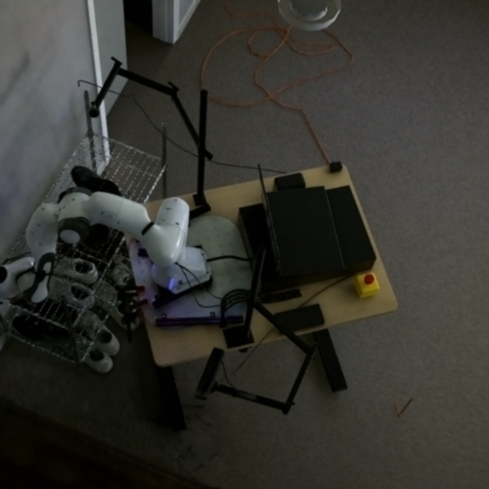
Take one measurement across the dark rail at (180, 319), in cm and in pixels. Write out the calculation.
Physical size ≈ 24.2 cm
Edge pixels: (155, 320), (220, 318)
Apparent size = √((220 - 155)² + (320 - 318)²) = 65 px
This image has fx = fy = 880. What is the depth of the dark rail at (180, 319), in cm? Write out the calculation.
Distance from the camera = focal length · physical size / apparent size = 880 · 24.2 / 65 = 327.6 cm
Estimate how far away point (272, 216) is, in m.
3.408
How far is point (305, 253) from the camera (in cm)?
334.6
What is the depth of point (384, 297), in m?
3.436
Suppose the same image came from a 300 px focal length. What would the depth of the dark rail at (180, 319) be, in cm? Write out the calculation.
Distance from the camera = focal length · physical size / apparent size = 300 · 24.2 / 65 = 111.7 cm
